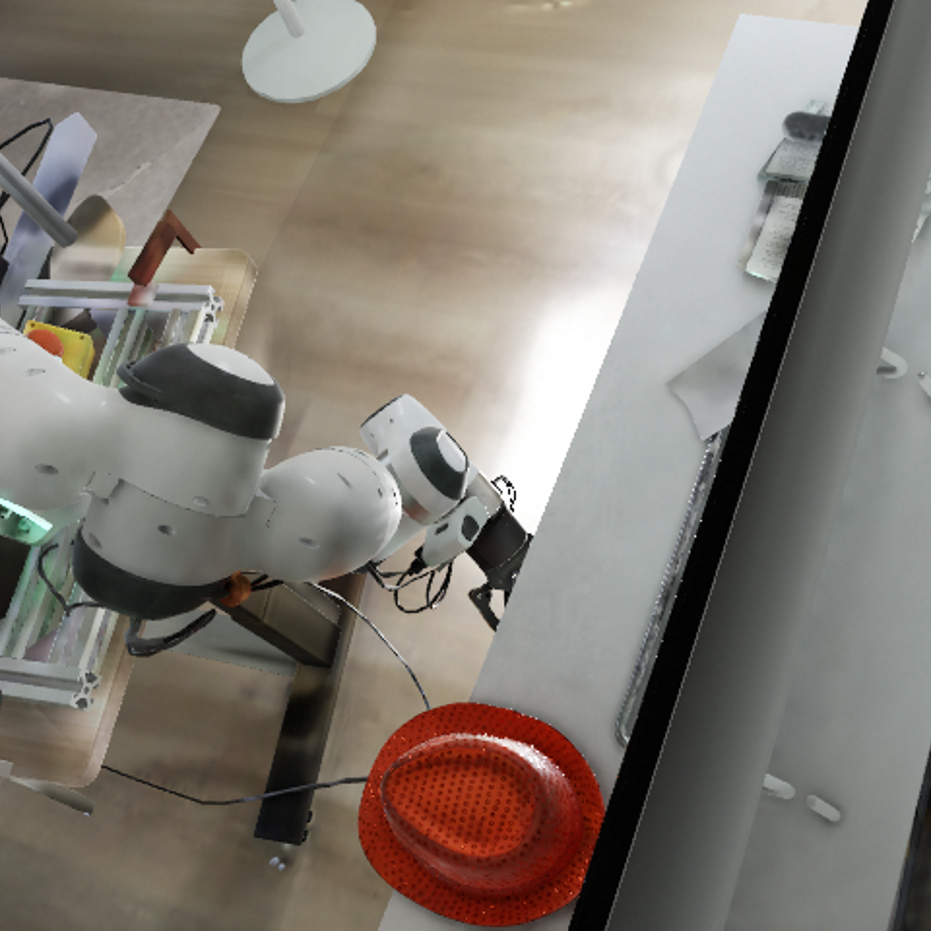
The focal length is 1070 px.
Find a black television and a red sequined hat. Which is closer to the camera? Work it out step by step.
Black television: at (827, 293), depth ≈ 59.1 cm
Red sequined hat: at (487, 786), depth ≈ 100.2 cm
Depths: 59.1 < 100.2
Answer: black television
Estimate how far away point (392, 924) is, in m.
1.050
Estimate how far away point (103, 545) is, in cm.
78.0
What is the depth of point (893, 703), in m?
1.044
